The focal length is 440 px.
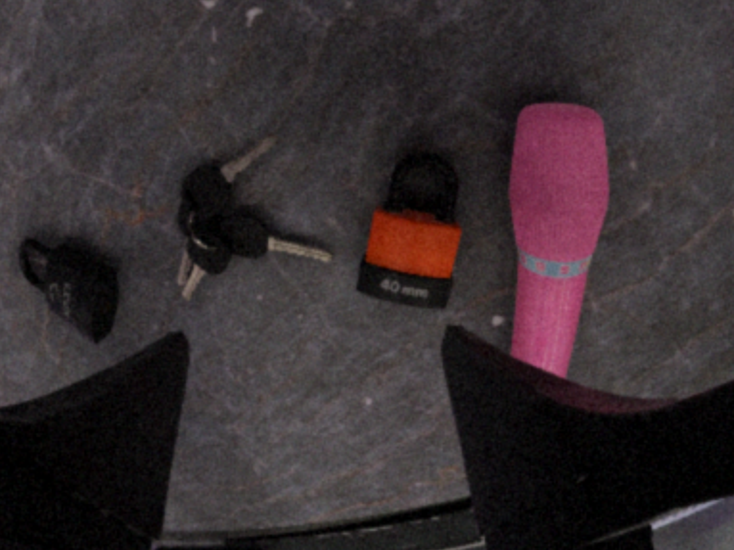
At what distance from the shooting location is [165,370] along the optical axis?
11.9 centimetres

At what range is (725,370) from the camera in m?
0.237

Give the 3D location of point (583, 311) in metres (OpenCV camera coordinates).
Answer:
(0.123, 0.020, 0.232)

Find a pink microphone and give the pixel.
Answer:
[575,207]

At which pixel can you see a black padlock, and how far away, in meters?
[91, 297], 0.234 meters

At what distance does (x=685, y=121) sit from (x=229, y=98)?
0.233 metres

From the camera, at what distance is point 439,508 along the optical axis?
33.3 centimetres

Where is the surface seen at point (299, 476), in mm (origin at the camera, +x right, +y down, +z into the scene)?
(-50, 160, 326)

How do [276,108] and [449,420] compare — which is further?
[449,420]

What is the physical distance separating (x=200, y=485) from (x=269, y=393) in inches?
6.25

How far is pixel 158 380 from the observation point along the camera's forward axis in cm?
11.3

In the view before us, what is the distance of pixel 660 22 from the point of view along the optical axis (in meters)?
0.158

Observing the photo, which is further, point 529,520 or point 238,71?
point 238,71

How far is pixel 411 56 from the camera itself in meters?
0.185

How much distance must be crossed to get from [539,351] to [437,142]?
0.111m

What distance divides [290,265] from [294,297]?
21mm

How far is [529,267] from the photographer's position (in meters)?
0.191

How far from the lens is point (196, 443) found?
32.7 centimetres

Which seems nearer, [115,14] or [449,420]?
[115,14]
